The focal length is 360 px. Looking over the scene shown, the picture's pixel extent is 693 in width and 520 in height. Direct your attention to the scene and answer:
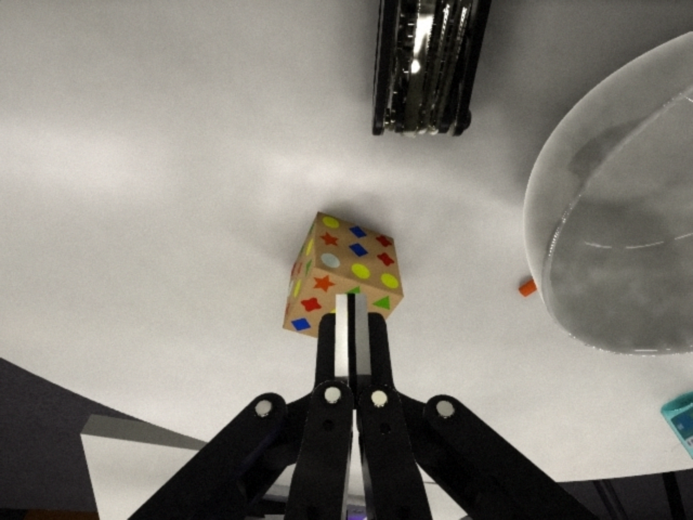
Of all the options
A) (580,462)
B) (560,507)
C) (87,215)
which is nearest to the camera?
(560,507)

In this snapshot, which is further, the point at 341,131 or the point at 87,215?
the point at 87,215

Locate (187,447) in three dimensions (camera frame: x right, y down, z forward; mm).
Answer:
(-198, 234, 453)

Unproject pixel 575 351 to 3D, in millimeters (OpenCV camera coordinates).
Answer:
(201, 80, 319)

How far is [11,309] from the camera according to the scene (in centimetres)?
28.5

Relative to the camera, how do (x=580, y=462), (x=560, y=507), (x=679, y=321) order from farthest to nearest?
(x=580, y=462) > (x=679, y=321) > (x=560, y=507)

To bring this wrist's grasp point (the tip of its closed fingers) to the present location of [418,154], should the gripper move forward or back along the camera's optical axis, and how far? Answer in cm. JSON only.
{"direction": "forward", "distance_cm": 5.6}

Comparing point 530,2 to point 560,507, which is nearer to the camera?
point 560,507

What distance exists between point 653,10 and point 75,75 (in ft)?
0.885

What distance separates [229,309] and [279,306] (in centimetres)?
4.0

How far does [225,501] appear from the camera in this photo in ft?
0.299

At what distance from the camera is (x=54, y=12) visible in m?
0.161

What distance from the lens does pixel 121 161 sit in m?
0.206

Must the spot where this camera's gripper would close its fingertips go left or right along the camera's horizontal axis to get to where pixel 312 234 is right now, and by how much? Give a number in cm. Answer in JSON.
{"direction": "left", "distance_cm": 2.3}

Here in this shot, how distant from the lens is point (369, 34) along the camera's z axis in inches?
6.55

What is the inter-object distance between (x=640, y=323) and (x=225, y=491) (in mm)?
216

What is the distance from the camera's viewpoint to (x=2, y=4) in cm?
15.9

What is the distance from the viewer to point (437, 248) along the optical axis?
24.6cm

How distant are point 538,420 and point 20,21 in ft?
1.687

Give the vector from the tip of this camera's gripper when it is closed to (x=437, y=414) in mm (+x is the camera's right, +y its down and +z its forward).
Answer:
(22, 22, -48)

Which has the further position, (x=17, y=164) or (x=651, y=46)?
(x=17, y=164)

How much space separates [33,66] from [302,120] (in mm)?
131

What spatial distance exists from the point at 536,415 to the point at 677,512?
565 mm

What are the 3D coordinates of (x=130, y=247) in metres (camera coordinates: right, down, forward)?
(-0.146, -0.008, 0.245)

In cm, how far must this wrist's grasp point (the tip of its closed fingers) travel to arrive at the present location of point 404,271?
11.9

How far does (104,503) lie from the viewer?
0.577 meters

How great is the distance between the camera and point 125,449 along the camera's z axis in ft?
1.481
